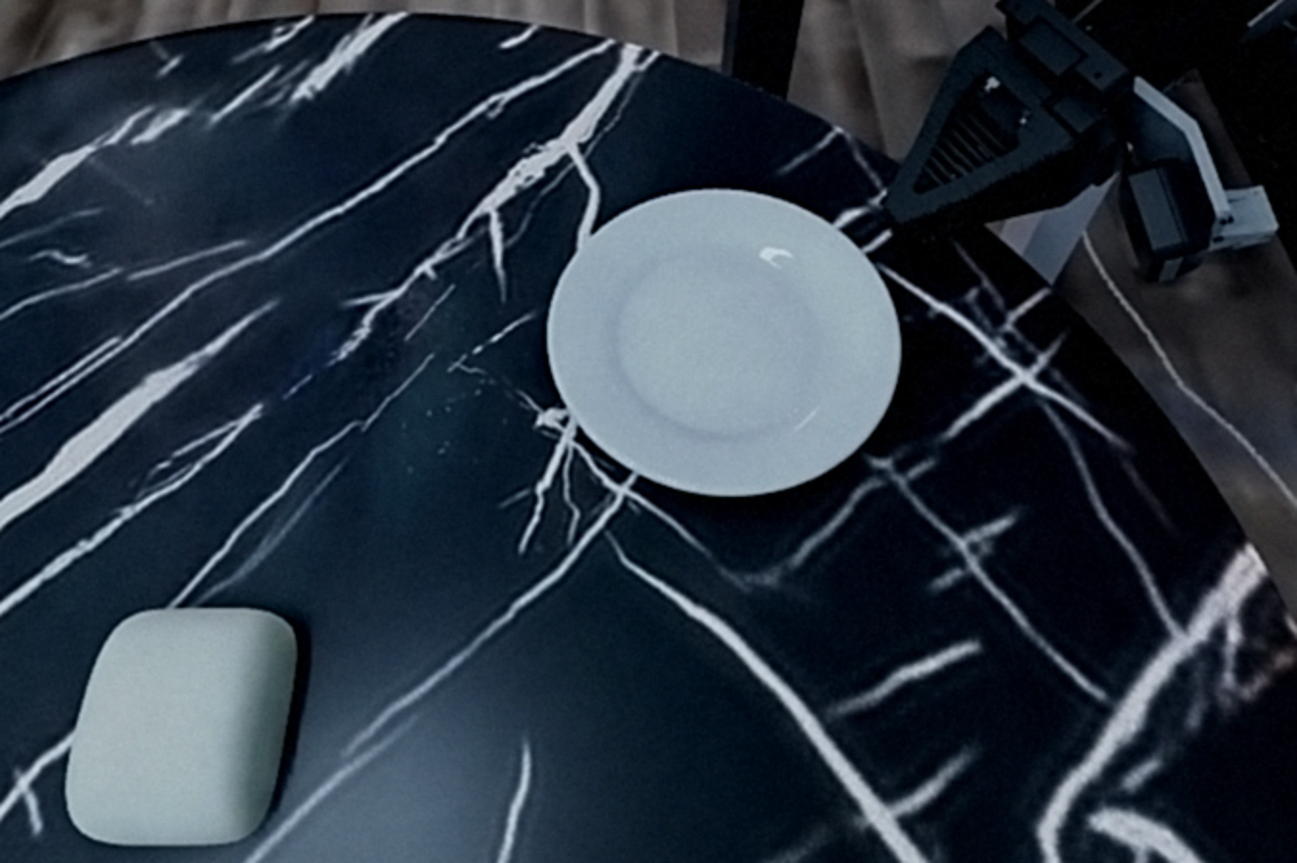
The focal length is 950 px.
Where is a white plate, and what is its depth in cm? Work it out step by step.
Position in the image: (741, 380)
Edge pixels: (547, 343), (901, 343)
Apparent size = 901 - 547 = 354 px
Actual size ≈ 15.4 cm
Depth = focal length · actual size / apparent size = 950 · 15.4 / 354 = 41.3 cm
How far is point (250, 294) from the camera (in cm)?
44.8
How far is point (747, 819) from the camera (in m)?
0.332
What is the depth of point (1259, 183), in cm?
138.5
